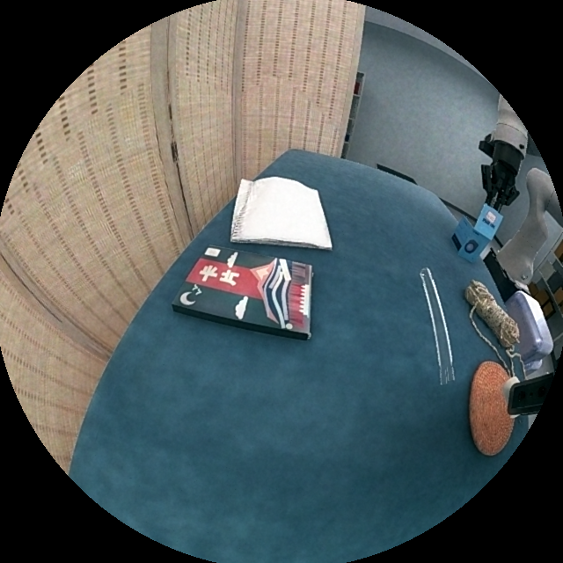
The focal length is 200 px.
From the camera, how far is the blue box at (470, 249) in cm? 32.8 centimetres
Which of the two, the surface at (130, 420) or the glass tube at (429, 285), is further from the camera? the glass tube at (429, 285)
Figure out the depth difference between the surface at (386, 215) and the closer surface at (387, 282)
I need it in cm. 14.4 centimetres
What distance is the round brown woven placemat at (485, 375) from the camera at in cm? 16.0 centimetres
Which is the more faraway one, the surface at (407, 238) or the surface at (381, 285)? the surface at (407, 238)
What depth would a depth sensor at the camera report for the surface at (347, 180) in cm? 52.9 centimetres
